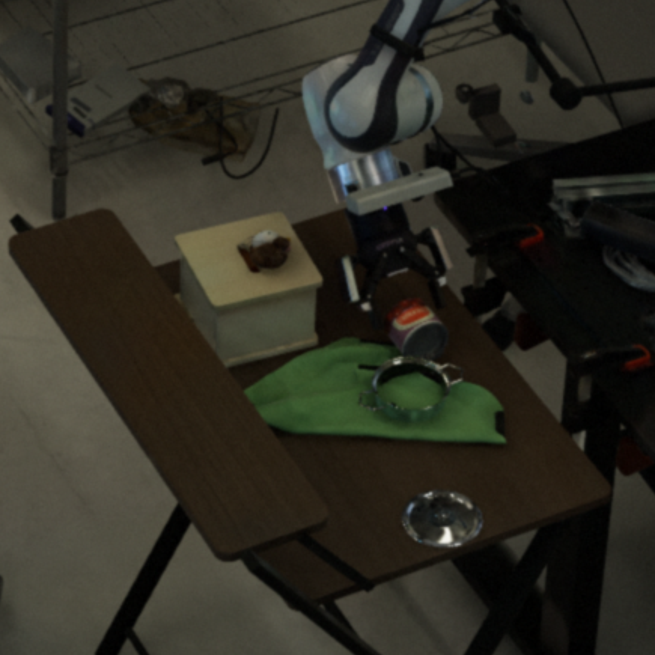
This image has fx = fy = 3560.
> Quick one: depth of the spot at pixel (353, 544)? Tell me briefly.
4.32 m or so.
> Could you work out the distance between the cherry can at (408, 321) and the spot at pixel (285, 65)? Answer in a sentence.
It comes to 1.74 m.
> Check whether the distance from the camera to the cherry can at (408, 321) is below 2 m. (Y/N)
N.
